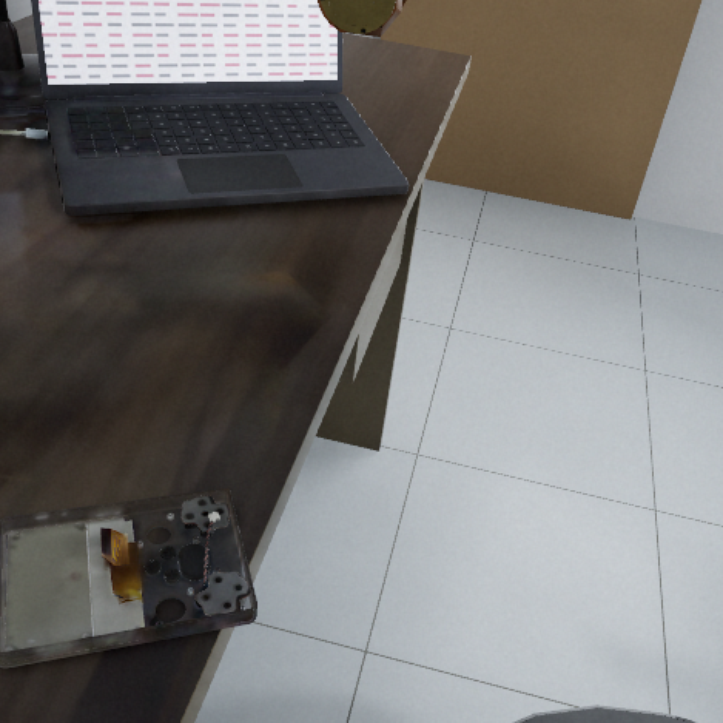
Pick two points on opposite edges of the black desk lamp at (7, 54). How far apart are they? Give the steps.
True size ≈ 10.5 cm
Edges: (7, 7), (7, 109)
Size in pixels = 109 - 7 = 102 px
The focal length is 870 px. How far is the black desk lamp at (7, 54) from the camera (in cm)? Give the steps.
Distance = focal length · true size / size in pixels = 870 · 10.5 / 102 = 89.6 cm
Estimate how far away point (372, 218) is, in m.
0.798
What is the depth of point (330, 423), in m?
1.632
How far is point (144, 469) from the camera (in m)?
0.509
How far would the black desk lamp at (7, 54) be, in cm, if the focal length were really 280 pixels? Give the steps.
Distance = focal length · true size / size in pixels = 280 · 10.5 / 102 = 28.8 cm
